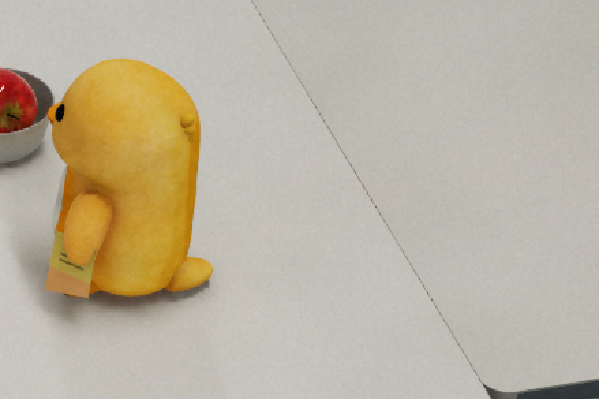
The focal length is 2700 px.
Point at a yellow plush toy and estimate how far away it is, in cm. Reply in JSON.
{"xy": [141, 170], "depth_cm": 235.6}
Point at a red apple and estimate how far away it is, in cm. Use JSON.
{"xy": [11, 103], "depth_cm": 259.8}
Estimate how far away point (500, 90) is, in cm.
278.6
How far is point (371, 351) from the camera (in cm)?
242.9
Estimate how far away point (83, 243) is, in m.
2.378
